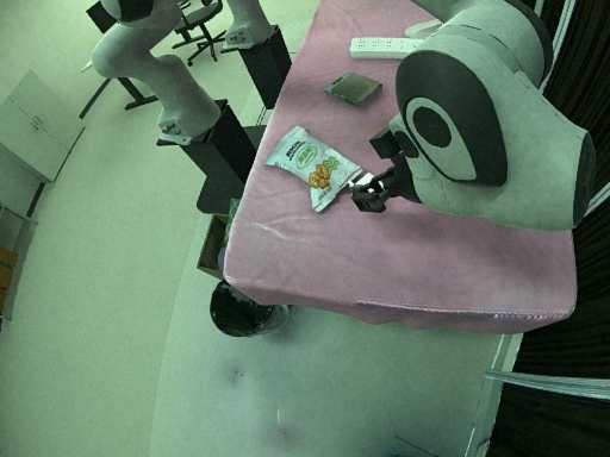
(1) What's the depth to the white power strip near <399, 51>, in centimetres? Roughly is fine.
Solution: 64 centimeters or so.
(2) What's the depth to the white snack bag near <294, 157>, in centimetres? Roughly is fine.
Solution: 55 centimeters or so.
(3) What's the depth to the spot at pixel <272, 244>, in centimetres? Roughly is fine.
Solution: 52 centimeters or so.
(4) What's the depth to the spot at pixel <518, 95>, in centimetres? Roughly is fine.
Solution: 12 centimeters or so.
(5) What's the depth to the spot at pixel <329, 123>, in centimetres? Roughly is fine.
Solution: 62 centimeters or so.
